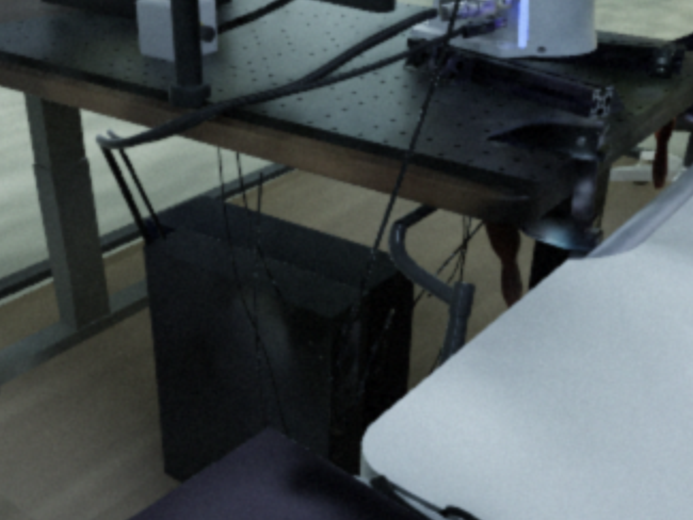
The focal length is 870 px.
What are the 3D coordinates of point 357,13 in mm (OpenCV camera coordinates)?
(16, -393, 1398)

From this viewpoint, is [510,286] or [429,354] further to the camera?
[429,354]

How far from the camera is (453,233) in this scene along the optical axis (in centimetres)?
241.3

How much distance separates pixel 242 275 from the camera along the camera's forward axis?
1214 mm

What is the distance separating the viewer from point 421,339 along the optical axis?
1.921 m

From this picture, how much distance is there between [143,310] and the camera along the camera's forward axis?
199.0 cm

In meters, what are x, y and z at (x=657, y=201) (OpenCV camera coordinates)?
(0.291, -0.054, 0.829)

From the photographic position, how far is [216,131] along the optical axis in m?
0.907

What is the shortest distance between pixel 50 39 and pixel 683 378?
3.143 ft

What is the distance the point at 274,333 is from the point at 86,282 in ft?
2.395

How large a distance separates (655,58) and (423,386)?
2.355 feet

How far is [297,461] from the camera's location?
0.434m

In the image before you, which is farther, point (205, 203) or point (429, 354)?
point (429, 354)

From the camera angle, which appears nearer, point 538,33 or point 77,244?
point 538,33

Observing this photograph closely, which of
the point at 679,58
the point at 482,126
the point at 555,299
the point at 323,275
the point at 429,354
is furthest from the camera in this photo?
the point at 429,354

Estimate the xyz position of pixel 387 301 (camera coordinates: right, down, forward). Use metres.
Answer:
(0.058, 0.060, 1.255)

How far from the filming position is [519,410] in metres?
0.521

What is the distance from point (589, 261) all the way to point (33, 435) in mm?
1215

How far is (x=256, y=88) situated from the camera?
983 mm

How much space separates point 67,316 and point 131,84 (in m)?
0.927

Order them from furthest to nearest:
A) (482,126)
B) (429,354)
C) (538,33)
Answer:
(429,354) > (538,33) > (482,126)

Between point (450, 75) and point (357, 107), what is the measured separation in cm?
15.7

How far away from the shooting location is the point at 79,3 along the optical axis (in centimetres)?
136.7
